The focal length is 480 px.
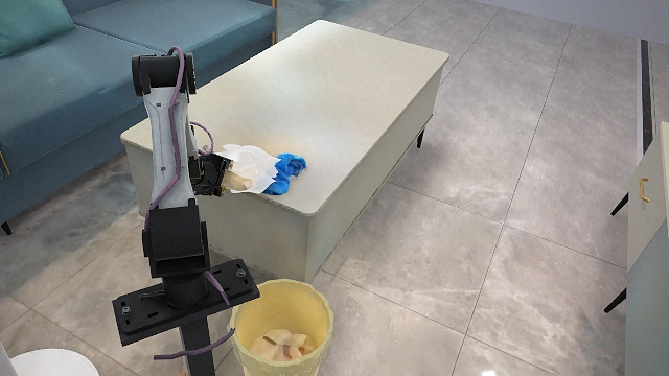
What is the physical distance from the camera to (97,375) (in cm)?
128.3

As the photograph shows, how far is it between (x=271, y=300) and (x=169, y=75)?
28.41 inches

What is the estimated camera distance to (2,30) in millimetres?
1832

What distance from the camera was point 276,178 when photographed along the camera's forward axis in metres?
1.227

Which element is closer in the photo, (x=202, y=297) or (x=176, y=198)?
(x=176, y=198)

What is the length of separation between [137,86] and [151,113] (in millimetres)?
54

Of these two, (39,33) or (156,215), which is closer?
(156,215)

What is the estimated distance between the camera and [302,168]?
1.290 m

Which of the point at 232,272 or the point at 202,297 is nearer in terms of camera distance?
the point at 202,297

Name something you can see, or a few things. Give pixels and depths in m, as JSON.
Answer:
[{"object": "thin white sheet", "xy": [250, 162], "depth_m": 1.205}]

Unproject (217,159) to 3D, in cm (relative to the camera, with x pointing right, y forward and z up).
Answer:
(-27.3, 111.4, 6.7)

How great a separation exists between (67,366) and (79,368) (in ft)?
0.114

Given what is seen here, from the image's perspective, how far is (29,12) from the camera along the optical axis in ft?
6.260

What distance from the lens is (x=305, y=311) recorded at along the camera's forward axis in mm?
1285

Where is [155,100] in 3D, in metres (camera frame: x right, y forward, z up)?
(-0.271, 0.719, 0.132)

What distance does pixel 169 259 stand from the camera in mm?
695

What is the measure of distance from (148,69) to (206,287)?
1.139 ft

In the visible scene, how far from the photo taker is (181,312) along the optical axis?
0.711 meters
